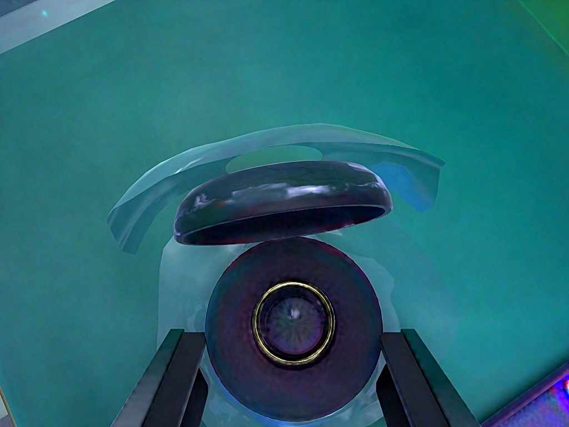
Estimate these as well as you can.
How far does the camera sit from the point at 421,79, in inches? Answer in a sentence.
I'd estimate 7.4 inches.
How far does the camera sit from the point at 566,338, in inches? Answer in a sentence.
I'd estimate 6.2 inches.
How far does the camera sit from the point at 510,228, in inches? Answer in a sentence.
I'd estimate 6.7 inches.
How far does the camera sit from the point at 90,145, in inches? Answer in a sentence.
I'd estimate 7.0 inches.
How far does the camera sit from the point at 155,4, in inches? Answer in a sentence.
I'd estimate 7.7 inches.
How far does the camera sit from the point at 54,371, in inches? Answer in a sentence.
I'd estimate 6.0 inches.
